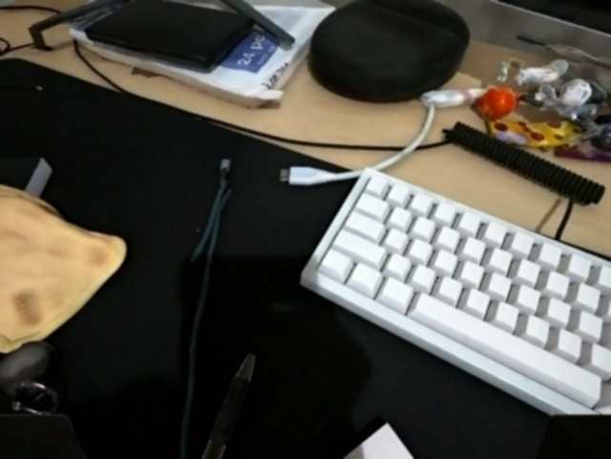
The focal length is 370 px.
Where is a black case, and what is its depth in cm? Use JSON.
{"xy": [391, 38], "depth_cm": 42.7}
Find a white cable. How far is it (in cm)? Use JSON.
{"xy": [309, 177], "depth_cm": 34.9}
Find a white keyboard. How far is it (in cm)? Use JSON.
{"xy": [464, 263], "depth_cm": 26.6}
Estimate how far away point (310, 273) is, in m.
0.274
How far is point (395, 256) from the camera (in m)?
0.270
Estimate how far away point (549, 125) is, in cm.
40.8
